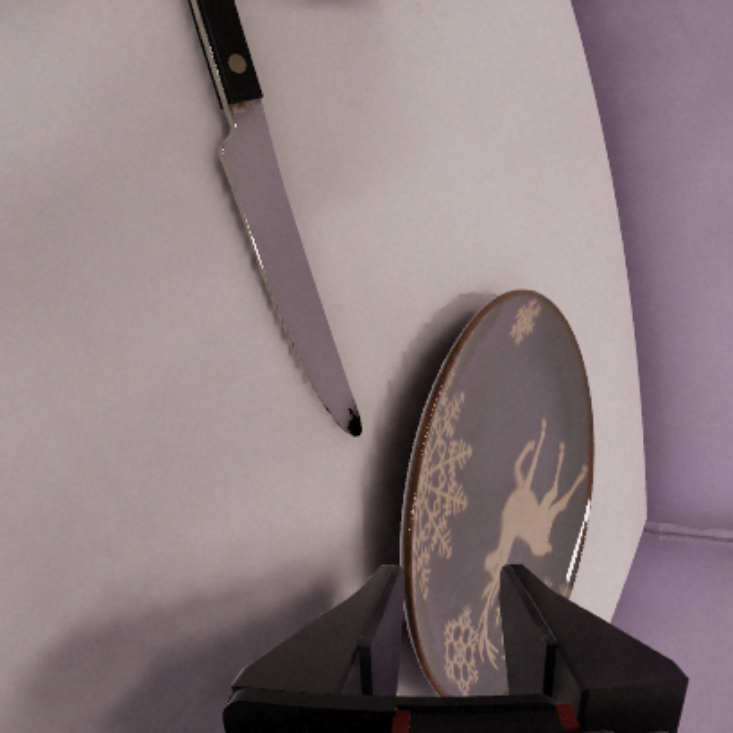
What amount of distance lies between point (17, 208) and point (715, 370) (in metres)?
0.637

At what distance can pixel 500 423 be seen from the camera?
26.3cm

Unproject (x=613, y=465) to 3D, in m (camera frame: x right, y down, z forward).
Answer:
(0.228, 0.089, 0.461)

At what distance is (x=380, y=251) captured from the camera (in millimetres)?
200

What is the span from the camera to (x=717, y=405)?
545 millimetres

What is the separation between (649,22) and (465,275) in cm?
39.8

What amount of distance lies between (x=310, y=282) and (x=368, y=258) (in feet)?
0.111

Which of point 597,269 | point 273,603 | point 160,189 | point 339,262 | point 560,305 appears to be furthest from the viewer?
point 597,269

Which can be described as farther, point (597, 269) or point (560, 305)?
point (597, 269)

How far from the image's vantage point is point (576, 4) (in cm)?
43.6

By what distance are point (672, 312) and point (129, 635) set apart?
1.935ft

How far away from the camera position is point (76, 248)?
0.375ft

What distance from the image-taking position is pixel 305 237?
17.1 centimetres

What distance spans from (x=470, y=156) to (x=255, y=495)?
0.189 meters

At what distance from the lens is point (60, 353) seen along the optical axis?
4.40 inches

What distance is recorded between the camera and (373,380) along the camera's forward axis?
197 millimetres

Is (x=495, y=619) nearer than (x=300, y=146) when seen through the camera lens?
No

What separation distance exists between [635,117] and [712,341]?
25.9 cm

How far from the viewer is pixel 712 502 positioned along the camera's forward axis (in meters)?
0.603

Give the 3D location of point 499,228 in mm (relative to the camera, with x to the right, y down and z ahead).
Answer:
(68, -73, 274)

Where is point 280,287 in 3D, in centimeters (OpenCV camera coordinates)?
(-2.6, -2.3, 15.9)

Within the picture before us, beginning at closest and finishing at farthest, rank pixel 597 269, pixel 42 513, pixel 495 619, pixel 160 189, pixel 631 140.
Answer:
1. pixel 42 513
2. pixel 160 189
3. pixel 495 619
4. pixel 597 269
5. pixel 631 140

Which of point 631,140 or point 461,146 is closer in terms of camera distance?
point 461,146
